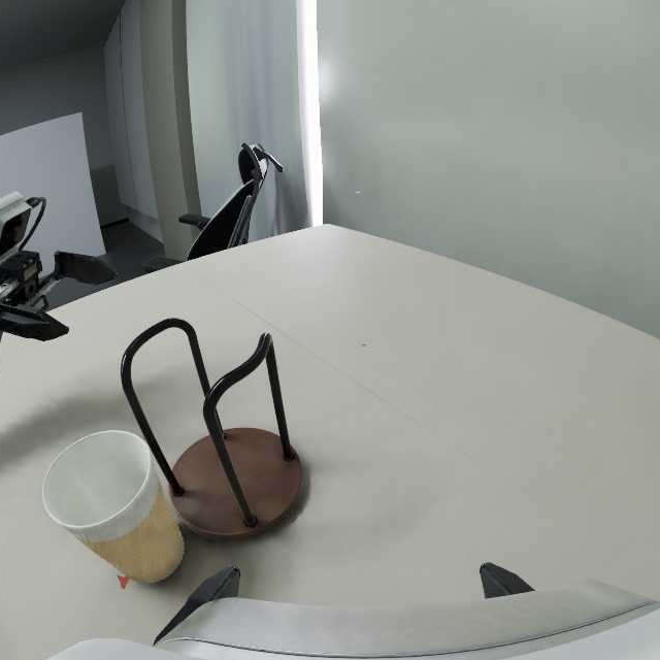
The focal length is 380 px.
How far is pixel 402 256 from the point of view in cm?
69.6

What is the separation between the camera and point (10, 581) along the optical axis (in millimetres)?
167

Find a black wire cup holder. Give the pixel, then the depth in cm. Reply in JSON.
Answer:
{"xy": [243, 468], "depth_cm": 26.9}

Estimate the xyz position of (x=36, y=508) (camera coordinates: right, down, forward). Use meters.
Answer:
(-0.252, 0.147, 0.229)

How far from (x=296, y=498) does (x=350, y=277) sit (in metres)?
0.42

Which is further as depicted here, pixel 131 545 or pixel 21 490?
pixel 21 490

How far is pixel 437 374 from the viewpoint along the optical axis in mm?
375

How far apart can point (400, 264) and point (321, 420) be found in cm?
40.6

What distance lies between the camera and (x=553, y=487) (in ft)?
0.78

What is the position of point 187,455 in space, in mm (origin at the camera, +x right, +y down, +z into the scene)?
(-116, 100, 280)

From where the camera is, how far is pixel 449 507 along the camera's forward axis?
0.24m

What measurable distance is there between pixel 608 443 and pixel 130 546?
0.38 metres

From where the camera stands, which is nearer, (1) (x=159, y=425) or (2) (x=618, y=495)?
(2) (x=618, y=495)

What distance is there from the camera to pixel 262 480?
10.19 inches

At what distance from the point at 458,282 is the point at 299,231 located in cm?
43.6

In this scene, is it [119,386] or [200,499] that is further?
[119,386]

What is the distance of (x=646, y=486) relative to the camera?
0.714 ft

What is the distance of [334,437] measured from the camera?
30.7 cm
